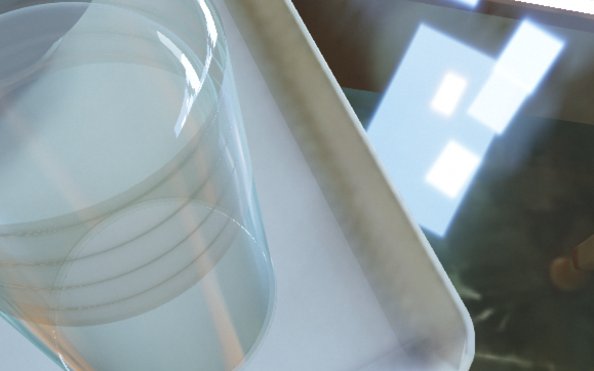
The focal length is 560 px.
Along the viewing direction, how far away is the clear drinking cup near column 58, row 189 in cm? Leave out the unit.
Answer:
6.9
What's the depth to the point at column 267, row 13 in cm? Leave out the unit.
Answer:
23.0
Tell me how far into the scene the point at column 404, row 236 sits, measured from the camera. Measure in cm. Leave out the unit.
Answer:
18.5
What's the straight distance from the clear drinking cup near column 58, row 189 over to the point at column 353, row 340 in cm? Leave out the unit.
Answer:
13.4
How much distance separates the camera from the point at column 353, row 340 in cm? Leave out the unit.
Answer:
18.5
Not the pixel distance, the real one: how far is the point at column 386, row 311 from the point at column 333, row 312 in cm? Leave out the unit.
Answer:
1.8
